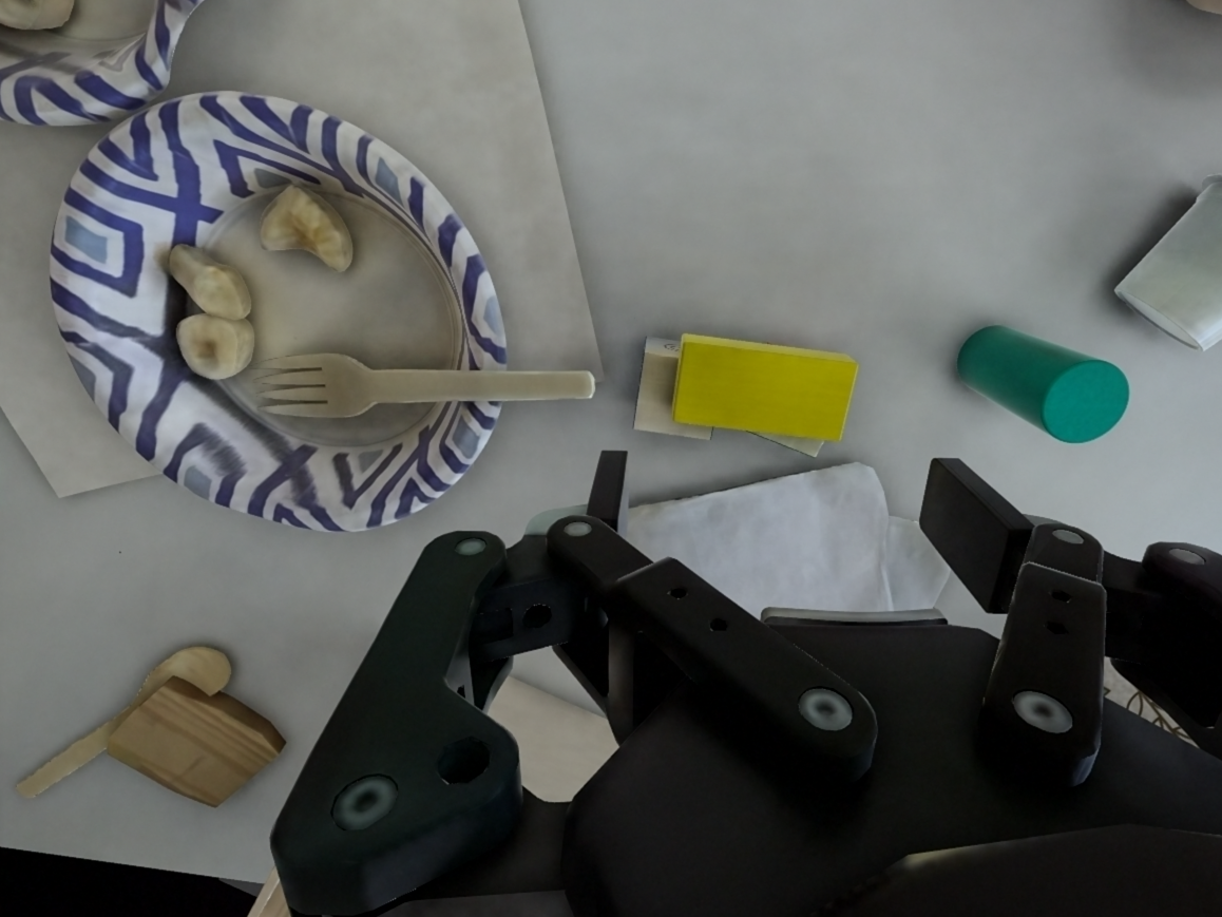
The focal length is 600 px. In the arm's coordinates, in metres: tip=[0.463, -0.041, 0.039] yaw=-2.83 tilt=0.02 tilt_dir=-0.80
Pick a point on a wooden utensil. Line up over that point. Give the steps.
Wooden utensil: pixel (209, 677)
Going straight down, the gripper lands at: (749, 423)
Offset right in the image ≈ -0.245 m
Offset up in the image ≈ -0.154 m
Image right, in the arm's axes = (cos(yaw), sin(yaw)) = (cos(-2.83), sin(-2.83)) = (-0.952, -0.307)
Image up, in the arm's axes = (-sin(yaw), cos(yaw)) = (0.307, -0.952)
Move = offset right × image right + offset up × image up = -0.245 × (-0.952, -0.307) + (-0.154) × (0.307, -0.952) = (0.186, 0.222) m
New position = tip + move = (0.463, -0.041) + (0.186, 0.222) = (0.649, 0.181) m
Length of the move = √(0.186² + 0.222²) = 0.290 m
Lined up already (within 0.02 m)? 0.290 ≥ 0.02, so no
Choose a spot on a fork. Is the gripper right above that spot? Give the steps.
Fork: pixel (352, 382)
Going straight down, the gripper lands at: (749, 423)
Offset right in the image ≈ -0.148 m
Offset up in the image ≈ 0.001 m
Image right, in the arm's axes = (cos(yaw), sin(yaw)) = (cos(-2.83), sin(-2.83)) = (-0.952, -0.307)
Image up, in the arm's axes = (-sin(yaw), cos(yaw)) = (0.307, -0.952)
Move = offset right × image right + offset up × image up = -0.148 × (-0.952, -0.307) + 0.001 × (0.307, -0.952) = (0.141, 0.044) m
New position = tip + move = (0.463, -0.041) + (0.141, 0.044) = (0.604, 0.003) m
Length of the move = √(0.141² + 0.044²) = 0.148 m
Lined up (within 0.02 m)? 0.148 ≥ 0.02, so no
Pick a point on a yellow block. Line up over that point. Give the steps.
Yellow block: pixel (812, 406)
Going straight down, the gripper lands at: (749, 423)
Offset right in the image ≈ 0.021 m
Offset up in the image ≈ 0.006 m
Image right, in the arm's axes = (cos(yaw), sin(yaw)) = (cos(-2.83), sin(-2.83)) = (-0.952, -0.307)
Image up, in the arm's axes = (-sin(yaw), cos(yaw)) = (0.307, -0.952)
Move = offset right × image right + offset up × image up = 0.021 × (-0.952, -0.307) + 0.006 × (0.307, -0.952) = (-0.018, -0.012) m
New position = tip + move = (0.463, -0.041) + (-0.018, -0.012) = (0.445, -0.053) m
Length of the move = √((-0.018)² + (-0.012)²) = 0.022 m
Lined up already (within 0.02 m)? 0.022 ≥ 0.02, so no
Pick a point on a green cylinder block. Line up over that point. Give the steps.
Green cylinder block: pixel (1071, 395)
Going straight down, the gripper lands at: (749, 423)
Offset right in the image ≈ 0.099 m
Offset up in the image ≈ 0.017 m
Image right, in the arm's axes = (cos(yaw), sin(yaw)) = (cos(-2.83), sin(-2.83)) = (-0.952, -0.307)
Image up, in the arm's axes = (-sin(yaw), cos(yaw)) = (0.307, -0.952)
Move = offset right × image right + offset up × image up = 0.099 × (-0.952, -0.307) + 0.017 × (0.307, -0.952) = (-0.089, -0.047) m
New position = tip + move = (0.463, -0.041) + (-0.089, -0.047) = (0.374, -0.088) m
Length of the move = √((-0.089)² + (-0.047)²) = 0.101 m
Lined up already (within 0.02 m)? 0.101 ≥ 0.02, so no
